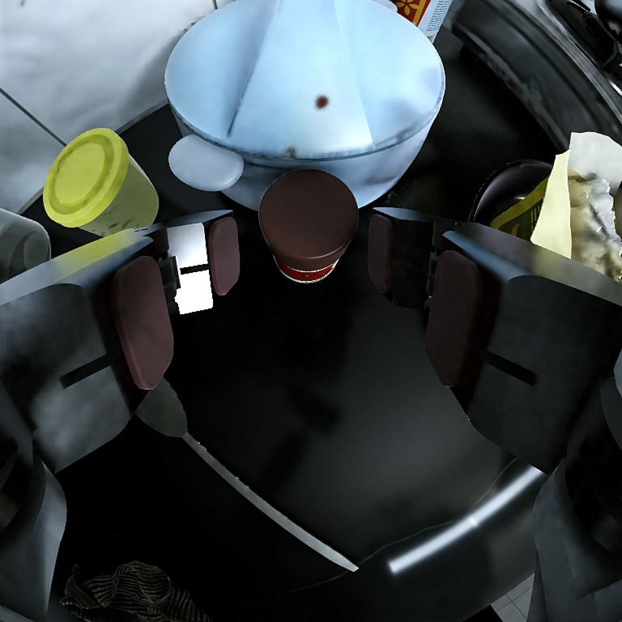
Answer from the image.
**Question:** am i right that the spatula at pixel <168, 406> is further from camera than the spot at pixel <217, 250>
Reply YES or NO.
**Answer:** YES

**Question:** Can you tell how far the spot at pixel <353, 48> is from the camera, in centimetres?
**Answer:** 14.3 centimetres

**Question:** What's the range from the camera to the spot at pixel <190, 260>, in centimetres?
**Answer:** 10.4 centimetres

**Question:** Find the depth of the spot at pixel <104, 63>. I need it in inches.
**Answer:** 6.6 inches

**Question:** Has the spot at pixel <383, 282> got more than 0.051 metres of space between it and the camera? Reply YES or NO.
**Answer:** YES

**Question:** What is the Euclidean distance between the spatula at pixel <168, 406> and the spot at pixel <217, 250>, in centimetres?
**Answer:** 19.0 centimetres

